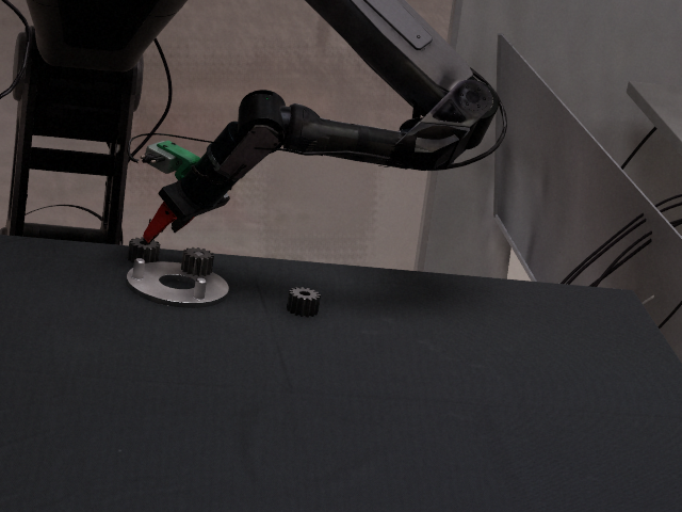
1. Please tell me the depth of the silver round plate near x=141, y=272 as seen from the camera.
2.97 metres
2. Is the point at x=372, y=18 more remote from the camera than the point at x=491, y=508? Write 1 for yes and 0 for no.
1
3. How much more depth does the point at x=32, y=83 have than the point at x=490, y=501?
0.76 metres
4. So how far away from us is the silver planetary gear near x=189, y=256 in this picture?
3.02 metres
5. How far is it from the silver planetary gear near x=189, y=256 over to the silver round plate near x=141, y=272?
0.08 metres
